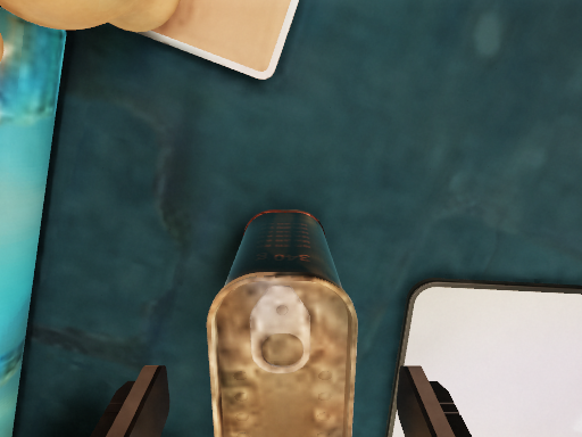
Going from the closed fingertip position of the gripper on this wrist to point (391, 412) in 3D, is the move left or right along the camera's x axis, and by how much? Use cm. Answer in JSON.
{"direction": "right", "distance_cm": 6.4}

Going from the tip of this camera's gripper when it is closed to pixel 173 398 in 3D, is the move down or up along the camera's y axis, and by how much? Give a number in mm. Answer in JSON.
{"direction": "down", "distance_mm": 50}

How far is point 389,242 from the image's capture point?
21.9 cm

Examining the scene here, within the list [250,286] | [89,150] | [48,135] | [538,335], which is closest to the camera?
[250,286]

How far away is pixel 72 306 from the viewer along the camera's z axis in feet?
0.751

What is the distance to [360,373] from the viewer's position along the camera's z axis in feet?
0.800

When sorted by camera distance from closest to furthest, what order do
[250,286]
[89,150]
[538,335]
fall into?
[250,286] → [89,150] → [538,335]

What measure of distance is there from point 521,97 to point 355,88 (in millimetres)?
81

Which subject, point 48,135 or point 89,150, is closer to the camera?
point 48,135

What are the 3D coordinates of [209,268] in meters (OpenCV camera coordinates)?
(-0.045, 0.027, 0.223)

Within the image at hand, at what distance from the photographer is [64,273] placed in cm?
22.3

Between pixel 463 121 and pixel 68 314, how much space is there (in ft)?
0.778

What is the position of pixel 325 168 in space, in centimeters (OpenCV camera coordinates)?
(1.8, -2.5, 20.7)

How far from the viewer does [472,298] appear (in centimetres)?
22.4

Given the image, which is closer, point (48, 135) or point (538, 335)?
point (48, 135)

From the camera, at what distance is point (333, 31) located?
0.188 meters

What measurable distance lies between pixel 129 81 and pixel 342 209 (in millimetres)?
123

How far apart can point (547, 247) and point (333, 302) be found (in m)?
0.152

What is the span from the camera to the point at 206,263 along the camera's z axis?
0.222m

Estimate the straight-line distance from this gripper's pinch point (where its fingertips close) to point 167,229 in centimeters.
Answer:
10.3

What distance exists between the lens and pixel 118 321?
0.232 m

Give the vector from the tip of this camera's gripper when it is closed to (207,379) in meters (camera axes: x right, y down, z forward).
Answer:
(-0.047, 0.037, 0.089)

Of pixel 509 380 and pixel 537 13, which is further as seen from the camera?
pixel 509 380

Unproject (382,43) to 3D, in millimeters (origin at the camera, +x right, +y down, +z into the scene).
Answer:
(43, -82, 190)

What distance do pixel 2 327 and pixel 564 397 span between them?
0.312 m

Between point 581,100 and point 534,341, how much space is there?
0.133 m

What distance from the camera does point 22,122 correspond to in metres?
0.166
